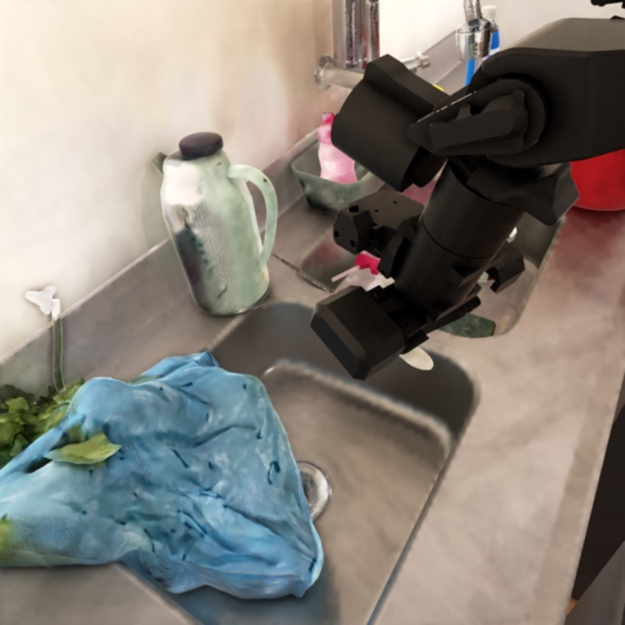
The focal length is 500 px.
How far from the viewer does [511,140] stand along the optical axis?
0.24 metres

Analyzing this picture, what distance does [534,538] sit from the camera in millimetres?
451

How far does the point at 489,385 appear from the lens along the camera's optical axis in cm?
58.2

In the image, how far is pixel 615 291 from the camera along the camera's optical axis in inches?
26.90

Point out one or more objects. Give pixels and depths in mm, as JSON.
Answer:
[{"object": "blue plastic bag", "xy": [125, 470], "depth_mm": 516}, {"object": "tall green container", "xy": [206, 250], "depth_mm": 625}]

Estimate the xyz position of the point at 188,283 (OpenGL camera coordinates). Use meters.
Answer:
(-0.171, 0.040, -0.693)

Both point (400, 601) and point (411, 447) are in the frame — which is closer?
point (400, 601)

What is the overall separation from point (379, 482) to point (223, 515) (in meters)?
0.21

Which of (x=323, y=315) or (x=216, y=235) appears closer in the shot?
(x=323, y=315)

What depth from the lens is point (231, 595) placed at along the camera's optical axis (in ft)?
1.84

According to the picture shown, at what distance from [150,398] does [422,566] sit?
321 millimetres

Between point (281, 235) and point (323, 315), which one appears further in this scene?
point (281, 235)

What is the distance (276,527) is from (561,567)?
0.28 metres

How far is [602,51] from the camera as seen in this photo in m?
0.21

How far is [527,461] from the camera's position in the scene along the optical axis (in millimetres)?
508

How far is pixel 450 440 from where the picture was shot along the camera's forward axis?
678mm

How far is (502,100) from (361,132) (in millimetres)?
101

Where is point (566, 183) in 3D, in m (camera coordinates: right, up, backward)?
(0.141, 0.072, -0.278)
